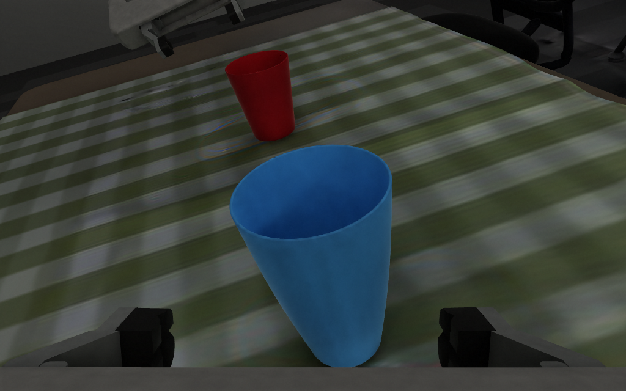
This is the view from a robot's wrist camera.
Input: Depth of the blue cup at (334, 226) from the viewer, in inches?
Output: about 10.4 in
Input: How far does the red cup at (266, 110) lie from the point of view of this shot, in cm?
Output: about 47.6 cm
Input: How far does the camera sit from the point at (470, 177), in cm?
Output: about 38.2 cm
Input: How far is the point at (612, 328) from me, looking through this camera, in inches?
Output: about 9.7 in
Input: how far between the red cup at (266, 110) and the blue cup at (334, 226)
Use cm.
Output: about 24.4 cm
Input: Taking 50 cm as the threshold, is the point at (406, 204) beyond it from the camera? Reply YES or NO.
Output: NO
